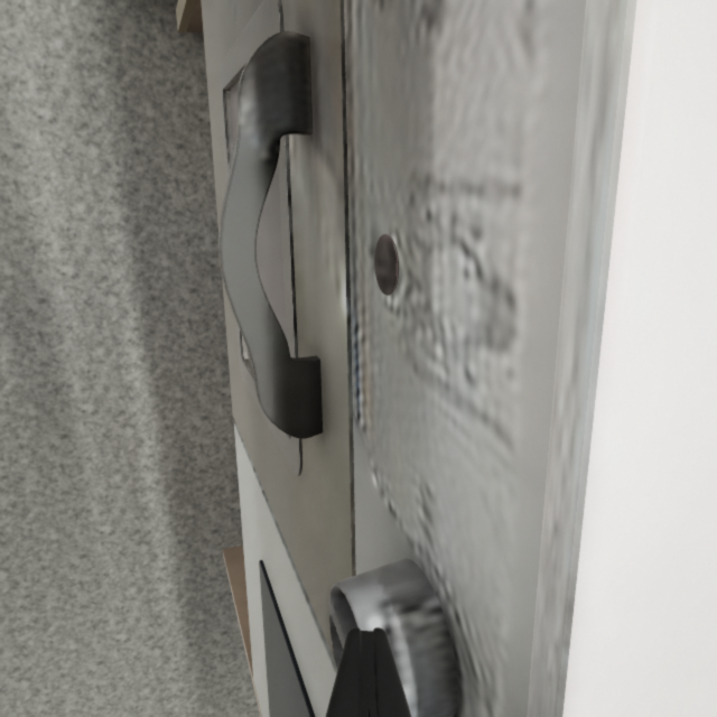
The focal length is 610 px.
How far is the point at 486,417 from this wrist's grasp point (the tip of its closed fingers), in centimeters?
4.6

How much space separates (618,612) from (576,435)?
0.03 metres

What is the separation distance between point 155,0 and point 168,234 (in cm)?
23.7

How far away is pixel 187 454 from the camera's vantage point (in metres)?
0.77

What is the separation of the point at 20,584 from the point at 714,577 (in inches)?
32.75

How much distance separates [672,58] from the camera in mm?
65

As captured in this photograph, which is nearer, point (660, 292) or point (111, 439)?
point (660, 292)

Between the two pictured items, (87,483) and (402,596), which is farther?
(87,483)

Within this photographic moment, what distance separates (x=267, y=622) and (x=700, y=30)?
1.440ft

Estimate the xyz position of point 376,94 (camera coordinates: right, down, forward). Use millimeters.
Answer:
(4, -64, 148)

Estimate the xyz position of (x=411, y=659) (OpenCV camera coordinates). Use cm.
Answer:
(1.2, 6.7, 13.6)

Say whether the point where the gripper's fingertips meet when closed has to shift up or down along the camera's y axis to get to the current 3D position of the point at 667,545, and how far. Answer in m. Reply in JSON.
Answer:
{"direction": "up", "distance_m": 0.023}

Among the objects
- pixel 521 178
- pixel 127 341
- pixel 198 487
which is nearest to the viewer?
pixel 521 178

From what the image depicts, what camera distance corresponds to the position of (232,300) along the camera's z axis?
20.6 centimetres

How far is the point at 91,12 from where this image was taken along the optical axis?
0.61 meters

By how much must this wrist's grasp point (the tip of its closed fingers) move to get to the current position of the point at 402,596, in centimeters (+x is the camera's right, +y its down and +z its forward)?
(0.9, 0.8, 4.5)

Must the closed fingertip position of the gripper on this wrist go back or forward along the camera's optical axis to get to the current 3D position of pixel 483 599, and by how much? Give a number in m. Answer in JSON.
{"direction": "forward", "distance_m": 0.023}

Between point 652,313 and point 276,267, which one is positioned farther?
point 276,267

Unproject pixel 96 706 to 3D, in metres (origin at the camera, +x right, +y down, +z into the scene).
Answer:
(-0.349, 0.463, 0.815)

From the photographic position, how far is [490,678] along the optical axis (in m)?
0.12

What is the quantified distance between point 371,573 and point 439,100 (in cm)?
11.1

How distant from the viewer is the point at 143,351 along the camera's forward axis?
0.72 m

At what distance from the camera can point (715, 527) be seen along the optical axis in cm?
8.7

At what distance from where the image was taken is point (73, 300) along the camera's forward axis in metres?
0.68

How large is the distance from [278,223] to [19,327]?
0.51m

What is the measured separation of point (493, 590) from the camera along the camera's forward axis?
0.388 ft

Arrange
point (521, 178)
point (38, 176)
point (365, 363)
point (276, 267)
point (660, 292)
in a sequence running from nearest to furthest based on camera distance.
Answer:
point (660, 292) < point (521, 178) < point (365, 363) < point (276, 267) < point (38, 176)
